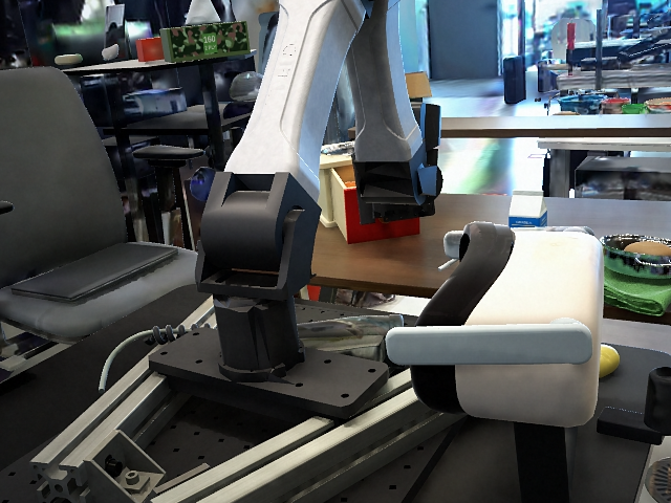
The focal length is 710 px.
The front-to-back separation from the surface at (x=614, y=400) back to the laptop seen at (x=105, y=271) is 1.16 meters.
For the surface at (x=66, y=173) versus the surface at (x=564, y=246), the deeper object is the surface at (x=66, y=173).
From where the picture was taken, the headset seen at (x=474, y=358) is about 0.42 meters away.
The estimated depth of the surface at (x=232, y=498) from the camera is 0.43 meters.
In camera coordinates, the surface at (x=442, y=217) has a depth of 1.17 meters.
